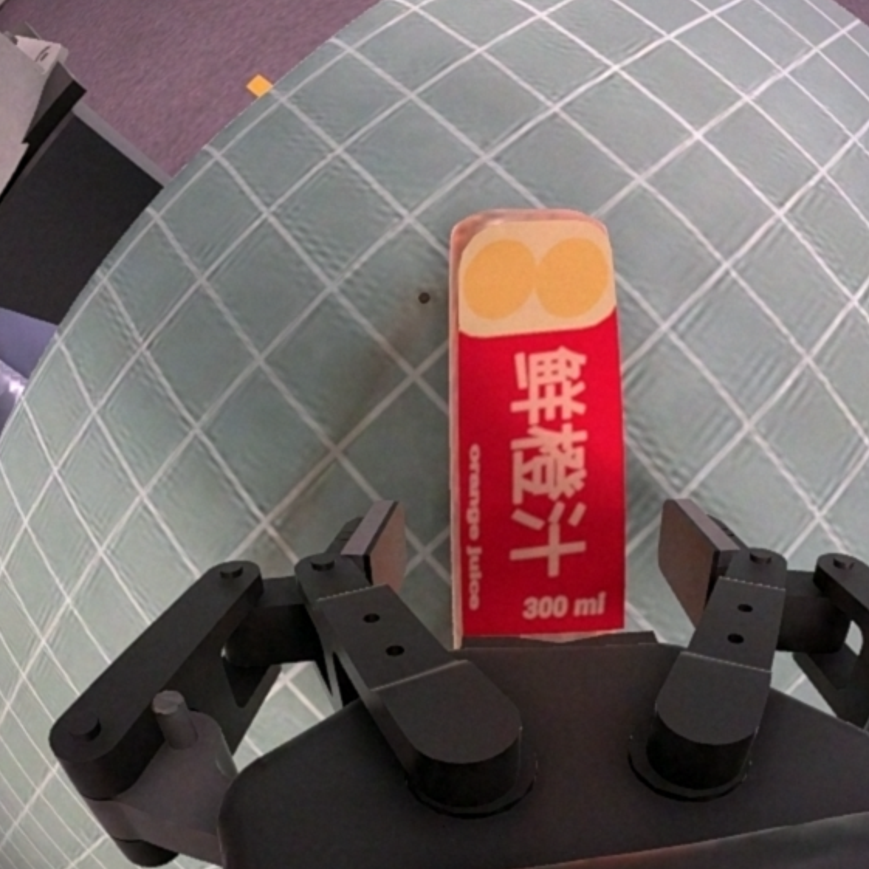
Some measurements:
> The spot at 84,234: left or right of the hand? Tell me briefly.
I'd say left.
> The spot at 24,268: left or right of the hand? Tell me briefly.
I'd say left.
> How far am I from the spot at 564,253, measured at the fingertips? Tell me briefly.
I estimate 7.7 cm.
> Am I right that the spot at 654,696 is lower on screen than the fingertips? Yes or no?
Yes.
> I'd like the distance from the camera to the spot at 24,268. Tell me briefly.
23.3 cm.
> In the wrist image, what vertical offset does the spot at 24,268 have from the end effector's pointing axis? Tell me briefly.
11.9 cm up.
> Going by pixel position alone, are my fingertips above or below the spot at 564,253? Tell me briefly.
The fingertips appear below the spot at 564,253 in the photo.
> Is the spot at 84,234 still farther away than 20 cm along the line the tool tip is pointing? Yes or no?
No.
